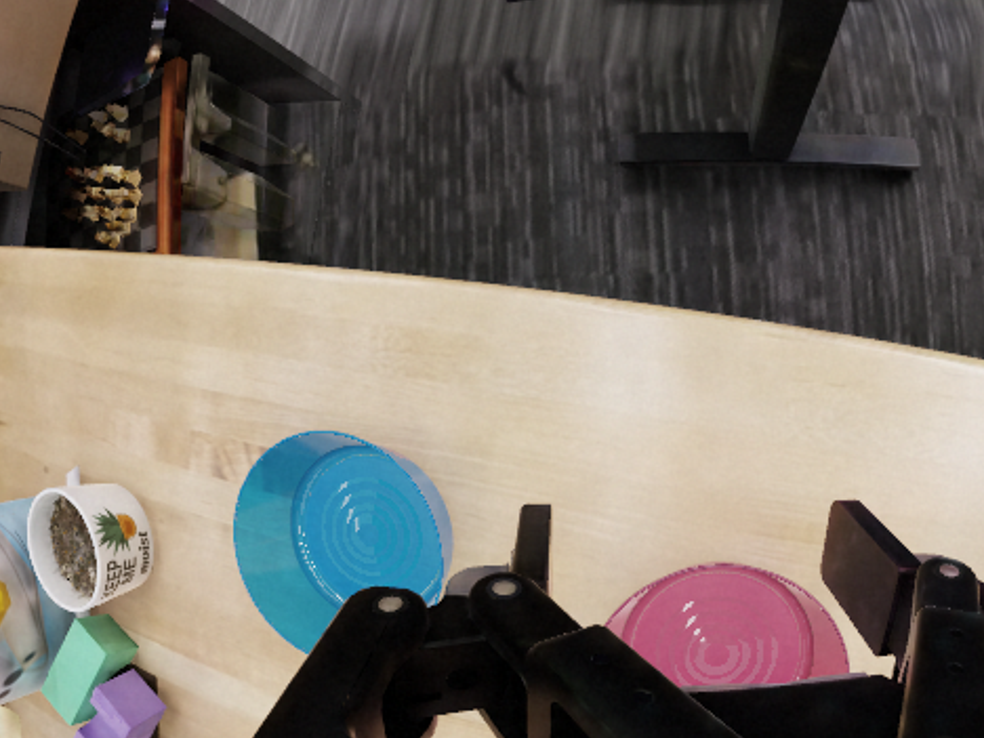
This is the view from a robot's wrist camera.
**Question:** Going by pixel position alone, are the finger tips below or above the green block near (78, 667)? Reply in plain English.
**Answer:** The finger tips appear above the green block near (78, 667) in the shot.

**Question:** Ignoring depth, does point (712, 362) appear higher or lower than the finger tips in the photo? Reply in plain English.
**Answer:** Point (712, 362) is higher in the photo.

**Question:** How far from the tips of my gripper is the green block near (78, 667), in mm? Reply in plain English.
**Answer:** The distance from the fingertips to the green block near (78, 667) is 440 mm.

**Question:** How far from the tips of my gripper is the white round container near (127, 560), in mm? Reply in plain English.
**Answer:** The distance from the fingertips to the white round container near (127, 560) is 370 mm.

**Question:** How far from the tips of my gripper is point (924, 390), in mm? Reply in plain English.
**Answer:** The distance from the fingertips to point (924, 390) is 203 mm.

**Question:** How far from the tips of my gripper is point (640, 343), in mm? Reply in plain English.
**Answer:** The distance from the fingertips to point (640, 343) is 174 mm.

